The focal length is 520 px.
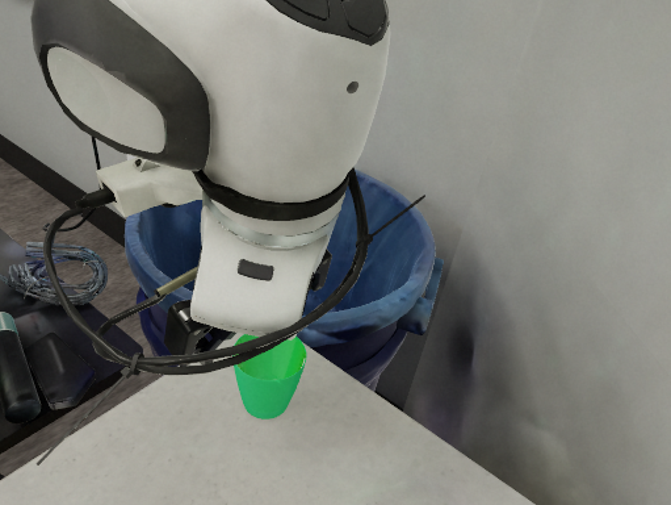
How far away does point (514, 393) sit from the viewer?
3.049 feet

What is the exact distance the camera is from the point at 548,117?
2.855ft

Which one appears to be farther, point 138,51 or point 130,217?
point 130,217

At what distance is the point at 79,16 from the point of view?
0.236m

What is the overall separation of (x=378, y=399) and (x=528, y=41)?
69.8 cm

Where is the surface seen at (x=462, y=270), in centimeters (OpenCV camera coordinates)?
(28.3, 4.0, 116.8)

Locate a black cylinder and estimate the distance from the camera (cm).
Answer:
[25, 400], 52.6 cm

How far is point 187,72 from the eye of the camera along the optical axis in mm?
238

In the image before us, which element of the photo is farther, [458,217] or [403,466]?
[458,217]

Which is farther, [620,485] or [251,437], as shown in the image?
[620,485]

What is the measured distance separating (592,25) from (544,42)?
12.7cm

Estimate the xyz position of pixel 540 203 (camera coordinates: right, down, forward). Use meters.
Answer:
(0.339, -0.081, 0.879)

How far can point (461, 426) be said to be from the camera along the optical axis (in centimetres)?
113.6

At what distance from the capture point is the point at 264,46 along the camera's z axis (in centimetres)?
21.5

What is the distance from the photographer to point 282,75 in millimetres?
221

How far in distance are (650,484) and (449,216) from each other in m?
0.681

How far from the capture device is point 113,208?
2169mm

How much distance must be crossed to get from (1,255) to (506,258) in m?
0.838
